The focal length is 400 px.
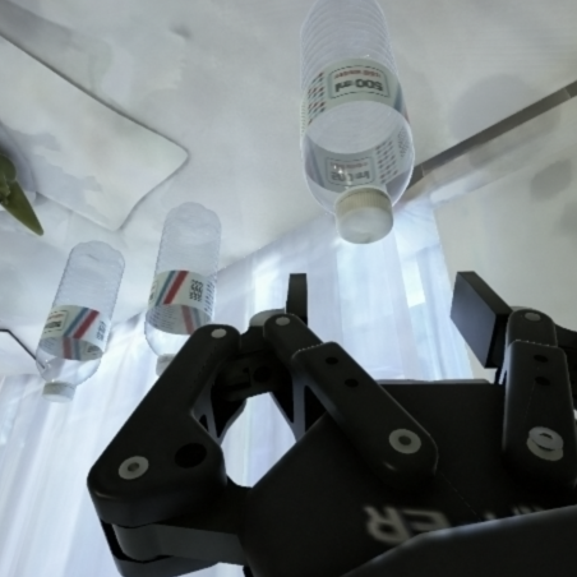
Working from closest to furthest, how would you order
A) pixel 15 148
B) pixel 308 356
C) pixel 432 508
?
pixel 432 508 → pixel 308 356 → pixel 15 148

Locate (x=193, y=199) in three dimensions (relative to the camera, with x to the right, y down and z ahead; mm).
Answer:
(-104, -97, 456)

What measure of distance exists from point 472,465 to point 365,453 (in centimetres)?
2.0

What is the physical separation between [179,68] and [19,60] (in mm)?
121

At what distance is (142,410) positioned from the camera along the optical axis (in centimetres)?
8.7

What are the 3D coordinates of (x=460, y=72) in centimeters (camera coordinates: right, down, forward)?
(14.2, -17.8, 33.4)

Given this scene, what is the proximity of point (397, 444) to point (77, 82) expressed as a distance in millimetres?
390

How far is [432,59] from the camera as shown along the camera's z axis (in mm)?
326

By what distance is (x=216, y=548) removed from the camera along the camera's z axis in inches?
2.83

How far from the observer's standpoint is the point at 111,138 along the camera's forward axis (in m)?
0.387

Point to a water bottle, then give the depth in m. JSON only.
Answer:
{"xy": [349, 87], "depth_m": 0.215}

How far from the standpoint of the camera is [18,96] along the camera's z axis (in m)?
0.354

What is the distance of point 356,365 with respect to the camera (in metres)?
0.091

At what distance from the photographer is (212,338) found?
0.113 meters

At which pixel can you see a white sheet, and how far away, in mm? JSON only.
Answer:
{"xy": [33, 109], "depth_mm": 364}

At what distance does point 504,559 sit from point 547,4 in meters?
0.384

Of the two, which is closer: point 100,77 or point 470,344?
point 470,344

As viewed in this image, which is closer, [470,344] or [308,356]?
[308,356]

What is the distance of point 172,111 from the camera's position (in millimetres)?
367
